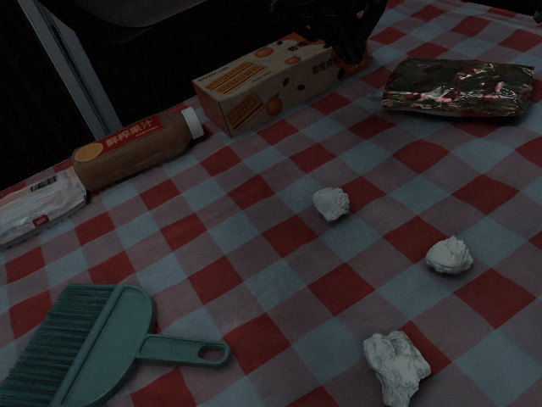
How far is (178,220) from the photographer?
51.2 cm

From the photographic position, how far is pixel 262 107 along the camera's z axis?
0.61 meters

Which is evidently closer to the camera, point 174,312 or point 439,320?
point 439,320

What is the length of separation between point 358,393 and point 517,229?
19.2cm

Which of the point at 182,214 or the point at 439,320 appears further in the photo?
the point at 182,214

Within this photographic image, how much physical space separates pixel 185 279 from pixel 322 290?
0.430ft

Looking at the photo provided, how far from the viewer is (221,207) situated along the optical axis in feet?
1.67

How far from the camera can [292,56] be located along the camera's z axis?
0.62 m

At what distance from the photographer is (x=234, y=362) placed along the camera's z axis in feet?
1.22

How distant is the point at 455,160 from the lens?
1.561 feet

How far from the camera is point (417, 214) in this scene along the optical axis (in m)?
0.44

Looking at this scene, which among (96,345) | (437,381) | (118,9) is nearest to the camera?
(118,9)

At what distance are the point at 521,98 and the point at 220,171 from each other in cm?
33.1

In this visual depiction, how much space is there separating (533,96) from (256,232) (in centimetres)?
33.7

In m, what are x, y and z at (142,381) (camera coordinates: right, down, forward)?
(-0.100, 0.139, 0.379)

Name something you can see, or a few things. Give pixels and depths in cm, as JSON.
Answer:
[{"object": "brown juice bottle", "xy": [160, 142], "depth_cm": 58.5}, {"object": "green brush", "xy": [77, 347], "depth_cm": 40.9}, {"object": "shiny snack bag", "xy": [499, 82], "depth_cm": 50.7}, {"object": "crumpled white ball", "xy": [449, 263], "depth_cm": 36.6}]

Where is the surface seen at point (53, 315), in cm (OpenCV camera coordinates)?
(-19.9, 10.2, 44.4)

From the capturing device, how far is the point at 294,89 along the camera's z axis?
619 mm
